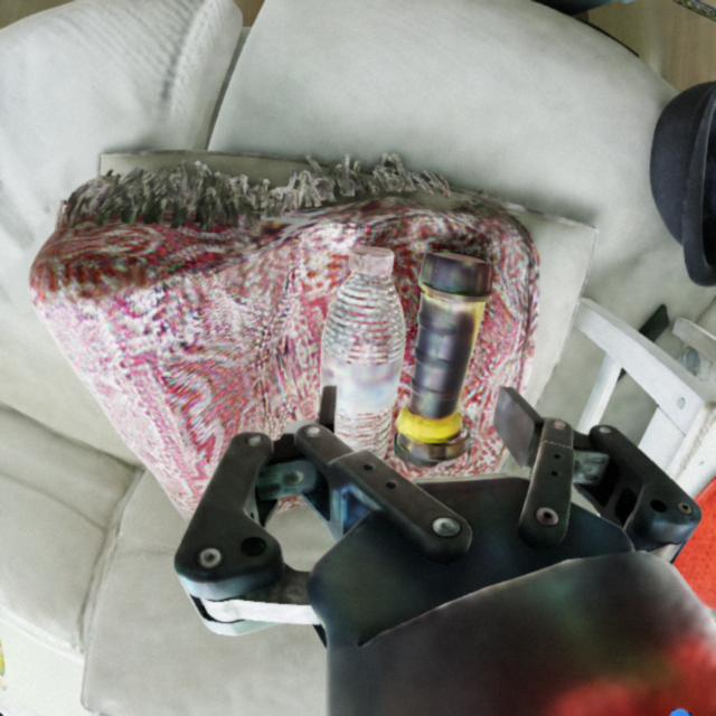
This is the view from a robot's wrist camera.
How far is point (267, 214) from me, looking through this camera? Round it.
approximately 0.23 m
The red patterned folded cloth near (204, 360) further away than point (589, 449)?
yes
Checking: how far is point (336, 335) from my camera right now? Round it.
approximately 0.24 m
